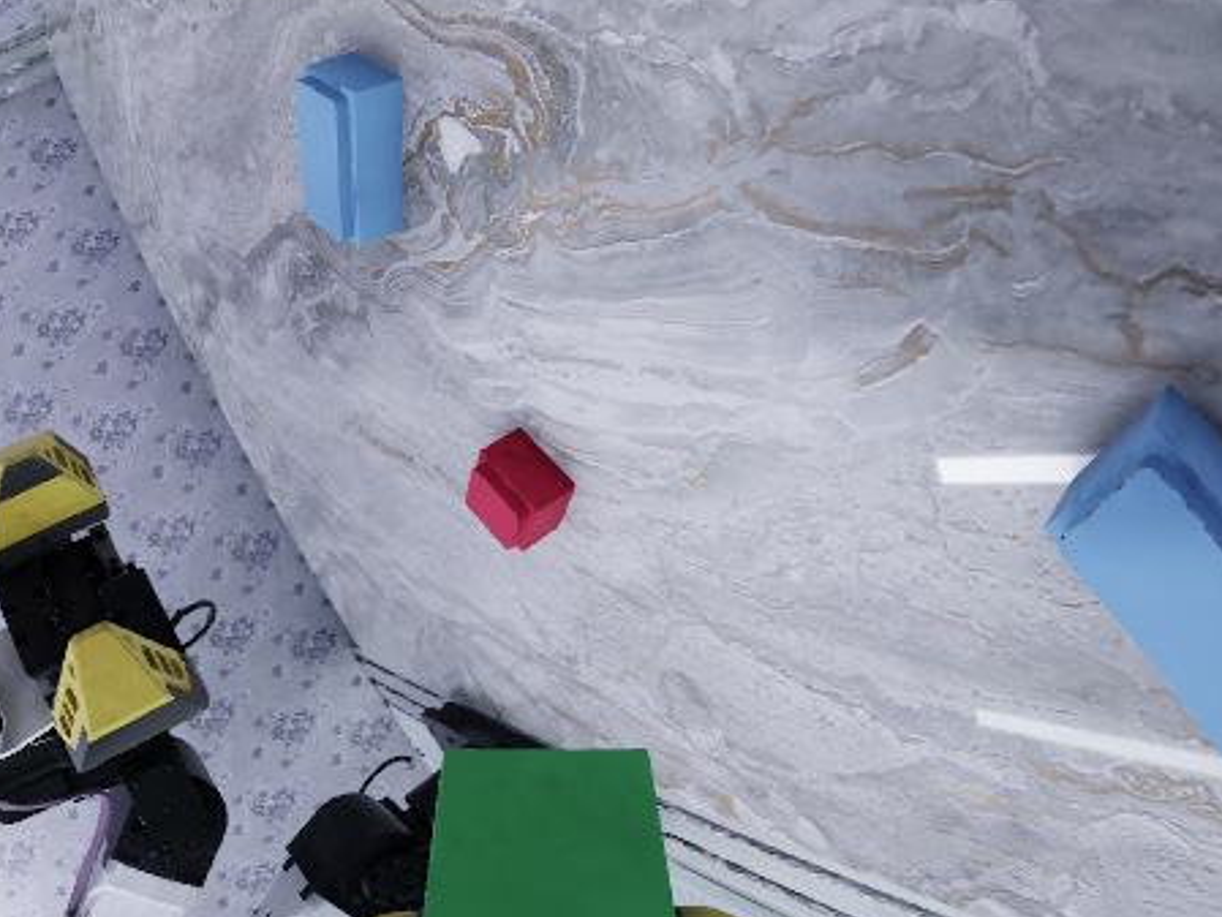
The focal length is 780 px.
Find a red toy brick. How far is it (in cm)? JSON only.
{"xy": [518, 502], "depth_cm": 27.2}
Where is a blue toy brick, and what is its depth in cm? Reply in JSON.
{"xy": [1111, 526], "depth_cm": 10.3}
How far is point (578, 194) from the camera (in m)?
0.191
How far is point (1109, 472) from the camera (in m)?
0.104
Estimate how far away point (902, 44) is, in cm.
10.5
